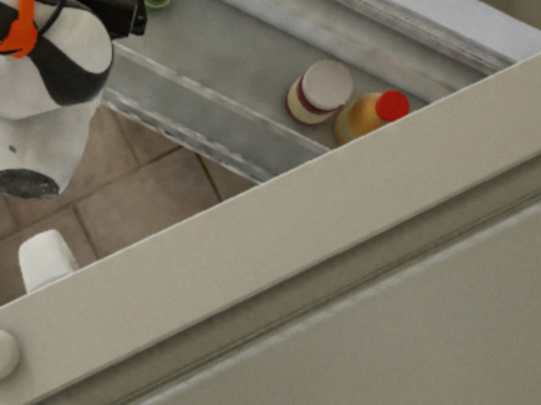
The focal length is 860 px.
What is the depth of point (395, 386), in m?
0.438
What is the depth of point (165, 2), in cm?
122.0
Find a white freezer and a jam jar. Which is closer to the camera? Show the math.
White freezer: pixel (320, 233), depth ≈ 45.1 cm
Jam jar: pixel (327, 80), depth ≈ 111.3 cm
Depths: 45.1 < 111.3
Answer: white freezer
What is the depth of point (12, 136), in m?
0.828
